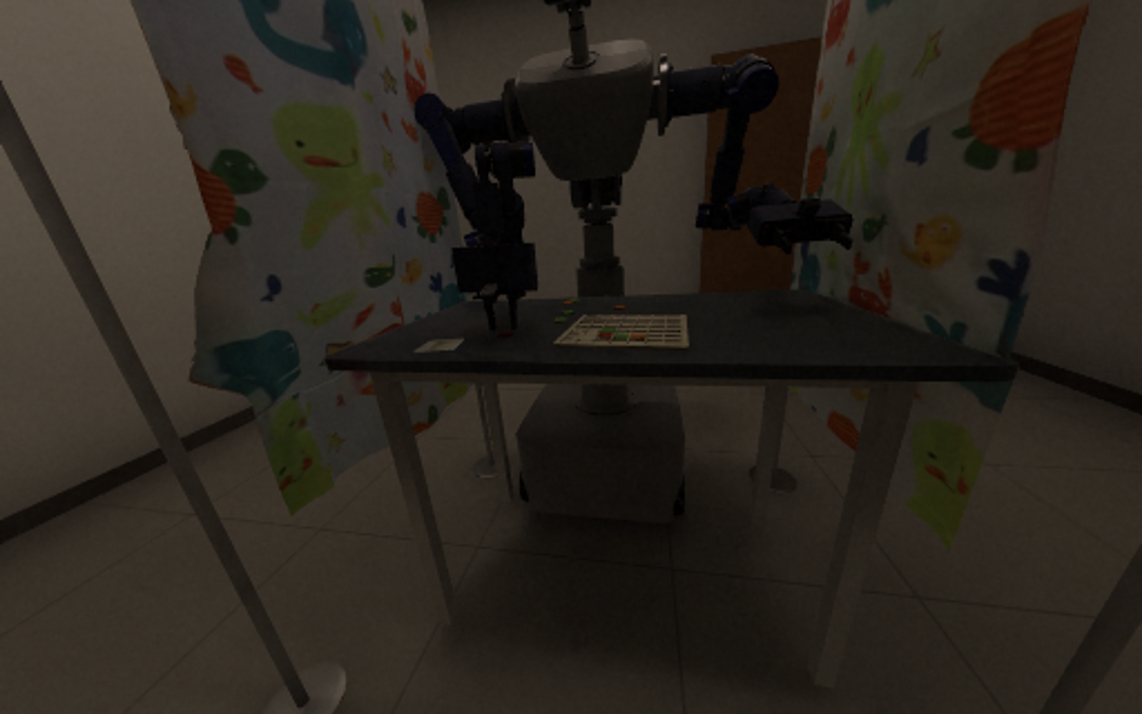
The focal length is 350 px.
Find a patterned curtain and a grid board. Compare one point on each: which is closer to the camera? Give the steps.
Patterned curtain: pixel (922, 121), depth ≈ 50.0 cm
Grid board: pixel (656, 331), depth ≈ 64.8 cm
Comparison: 50.0 < 64.8
Closer to the camera: patterned curtain
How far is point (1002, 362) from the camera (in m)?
0.429
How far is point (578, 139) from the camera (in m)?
0.902
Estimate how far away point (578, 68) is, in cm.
81.8
